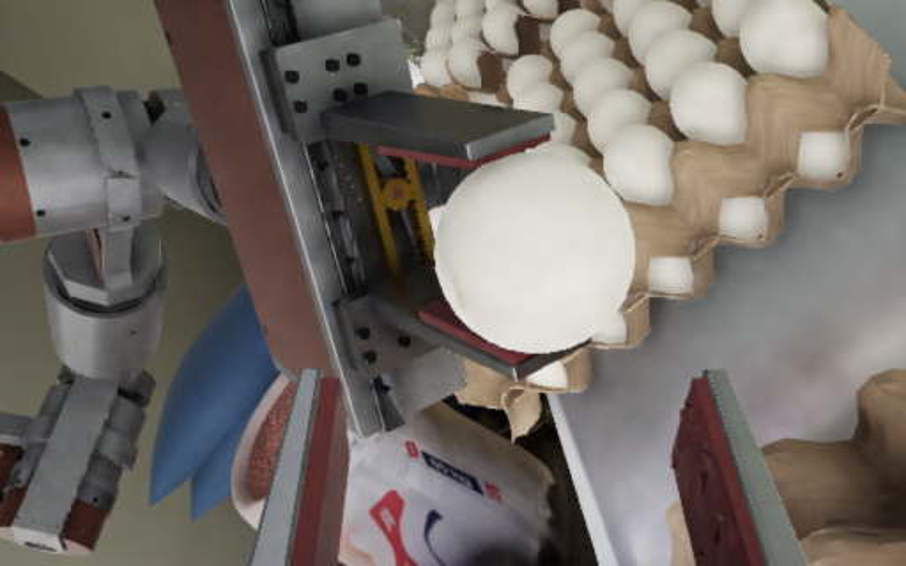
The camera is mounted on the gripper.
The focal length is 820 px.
the egg near 540,223 grip opening - 4.0 centimeters
